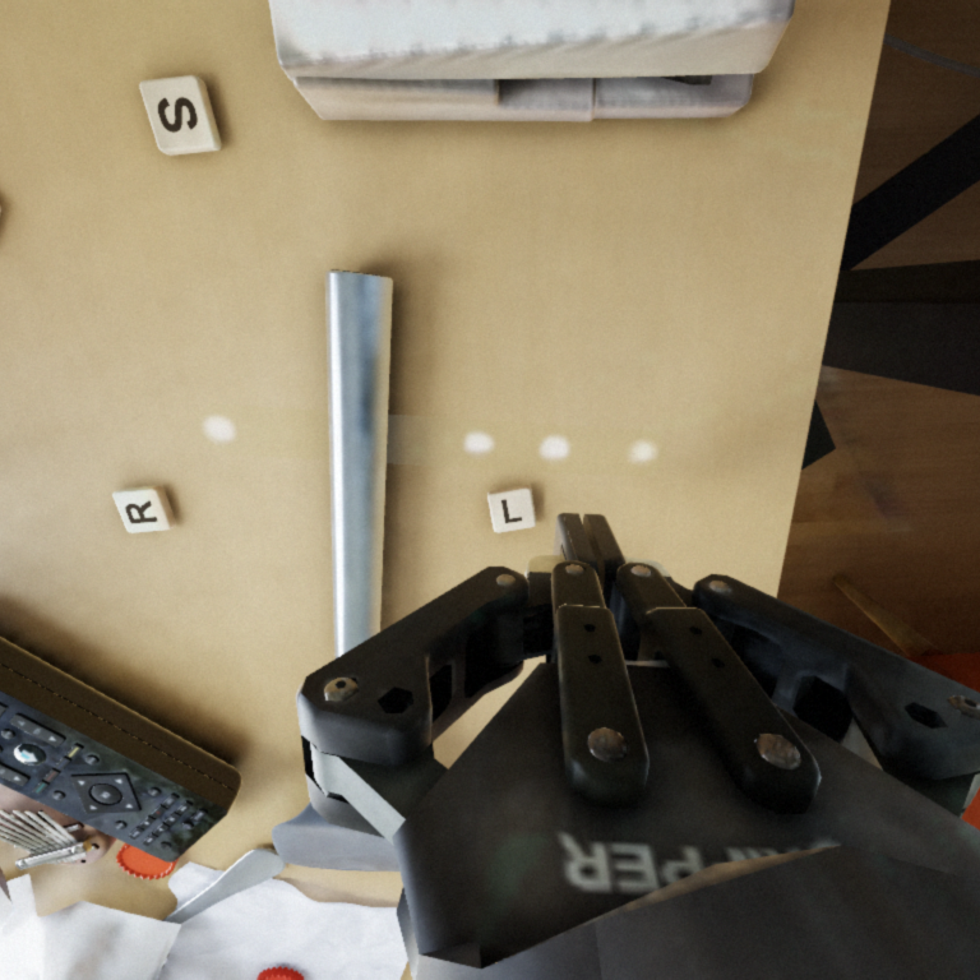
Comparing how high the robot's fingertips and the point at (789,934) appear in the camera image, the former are higher.
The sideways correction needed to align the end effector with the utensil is 18.4 cm to the left.
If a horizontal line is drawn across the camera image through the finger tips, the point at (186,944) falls below it.
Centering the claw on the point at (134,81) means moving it 14.2 cm to the left and 14.4 cm up.
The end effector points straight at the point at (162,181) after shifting 14.1 cm to the left and 11.6 cm up.
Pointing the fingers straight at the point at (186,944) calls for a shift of 23.5 cm to the left and 31.4 cm down.
